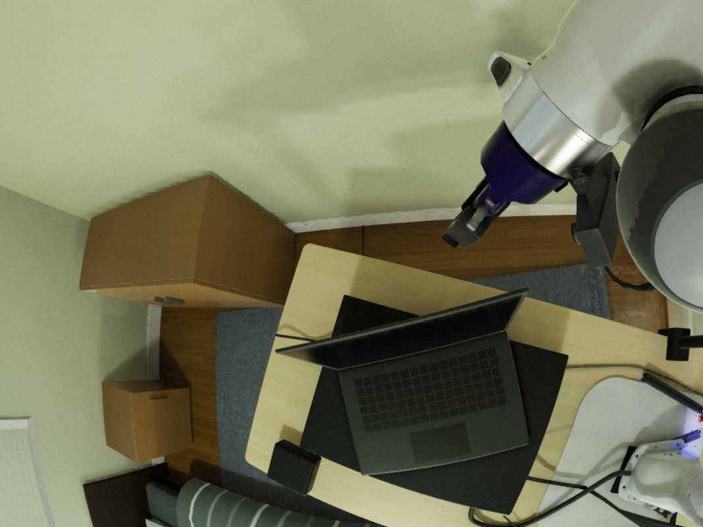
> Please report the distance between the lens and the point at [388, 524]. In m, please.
0.586
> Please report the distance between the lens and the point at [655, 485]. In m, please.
0.325
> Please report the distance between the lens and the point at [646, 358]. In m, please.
0.495
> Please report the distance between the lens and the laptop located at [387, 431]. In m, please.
0.556
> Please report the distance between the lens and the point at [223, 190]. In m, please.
1.279
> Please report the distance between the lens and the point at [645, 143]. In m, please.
0.087
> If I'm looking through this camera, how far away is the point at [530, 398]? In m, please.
0.502
